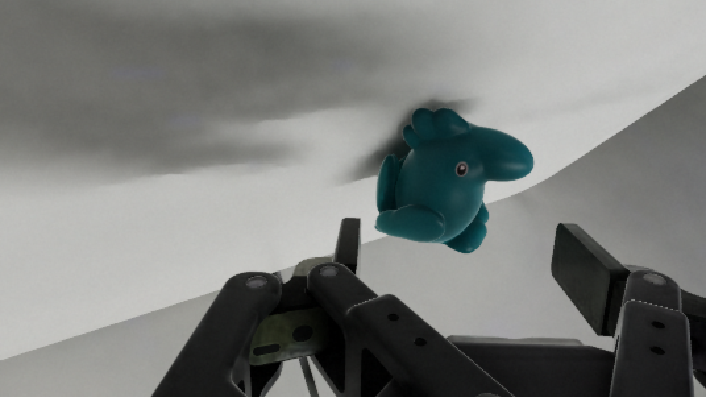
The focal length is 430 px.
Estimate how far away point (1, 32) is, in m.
0.08
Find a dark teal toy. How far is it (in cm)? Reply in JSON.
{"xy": [440, 172], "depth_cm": 18.3}
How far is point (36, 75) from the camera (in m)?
0.10
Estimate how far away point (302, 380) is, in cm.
34.7
